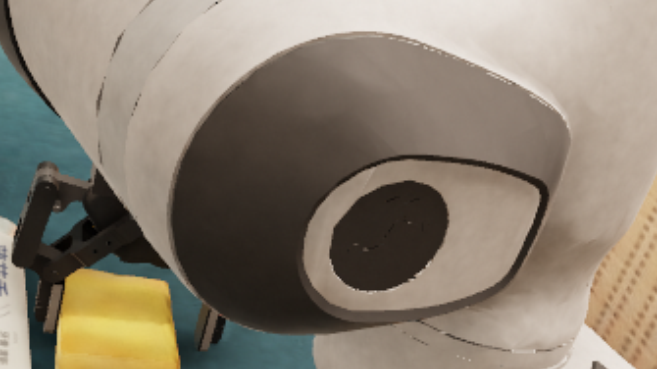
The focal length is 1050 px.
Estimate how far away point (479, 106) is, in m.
0.260
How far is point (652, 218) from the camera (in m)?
1.128
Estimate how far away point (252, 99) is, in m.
0.234
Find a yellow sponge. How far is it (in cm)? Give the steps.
Location: (93, 346)
Edges: (57, 328), (176, 339)
Apparent size = sqrt((176 - 57)^2 + (339 - 328)^2) = 120 px
True size ≈ 7.0 cm
Depth = focal length * true size / apparent size = 1050 * 7.0 / 120 = 61.2 cm
